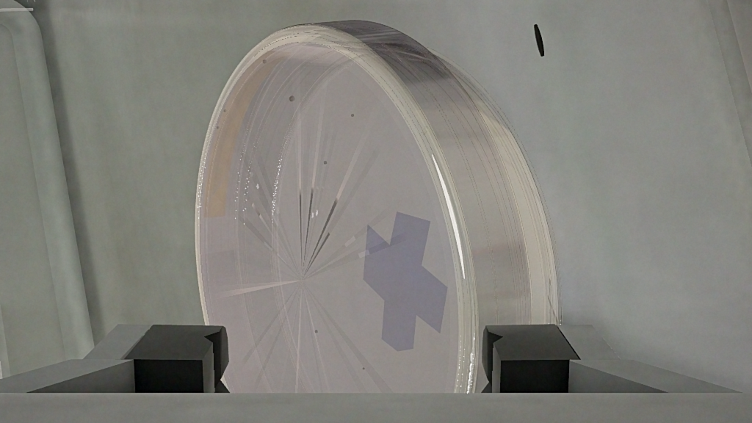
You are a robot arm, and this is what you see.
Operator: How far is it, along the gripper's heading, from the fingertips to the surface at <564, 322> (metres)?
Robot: roughly 0.014 m
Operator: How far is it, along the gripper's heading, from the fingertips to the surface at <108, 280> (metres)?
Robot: roughly 0.183 m
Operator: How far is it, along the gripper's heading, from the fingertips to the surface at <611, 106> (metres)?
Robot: roughly 0.010 m
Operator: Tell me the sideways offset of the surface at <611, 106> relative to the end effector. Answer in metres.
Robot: 0.037 m right
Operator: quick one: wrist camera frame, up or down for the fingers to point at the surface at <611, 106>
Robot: up
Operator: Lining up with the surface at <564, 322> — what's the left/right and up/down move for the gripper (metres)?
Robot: 0.033 m right, 0.003 m up
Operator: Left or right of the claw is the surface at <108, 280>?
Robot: left
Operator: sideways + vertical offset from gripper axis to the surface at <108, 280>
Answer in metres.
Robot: 0.093 m left, 0.034 m down
